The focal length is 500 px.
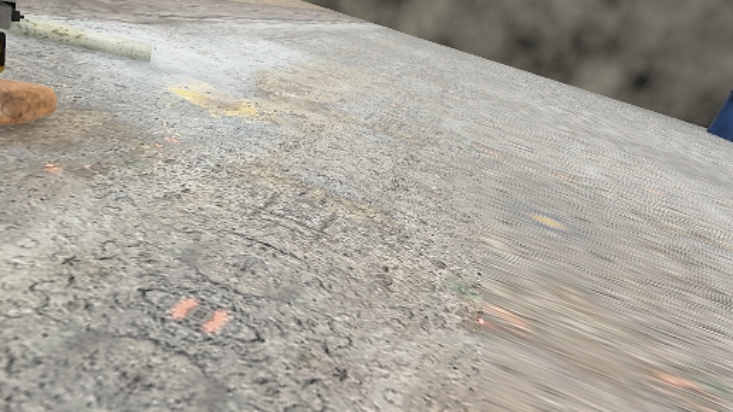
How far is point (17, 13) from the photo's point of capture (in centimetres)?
50.1

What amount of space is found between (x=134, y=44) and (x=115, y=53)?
0.122ft

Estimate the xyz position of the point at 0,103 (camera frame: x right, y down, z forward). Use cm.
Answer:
(-38.8, -10.7, 48.7)

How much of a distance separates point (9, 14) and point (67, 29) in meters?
0.411

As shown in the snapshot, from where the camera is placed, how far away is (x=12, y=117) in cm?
50.4

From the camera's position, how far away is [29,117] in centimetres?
52.1

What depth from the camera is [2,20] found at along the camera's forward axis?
481mm

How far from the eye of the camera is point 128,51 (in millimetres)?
891

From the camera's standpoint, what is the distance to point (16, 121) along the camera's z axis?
51.0 centimetres

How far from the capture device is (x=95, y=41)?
863 millimetres

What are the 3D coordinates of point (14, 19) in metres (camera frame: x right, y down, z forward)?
(-0.381, -0.198, 0.500)

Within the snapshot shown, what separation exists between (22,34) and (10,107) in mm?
435

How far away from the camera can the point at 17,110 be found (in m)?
0.506

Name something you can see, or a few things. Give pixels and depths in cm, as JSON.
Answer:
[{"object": "pale speckled pipe", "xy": [114, 41], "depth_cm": 87.7}]
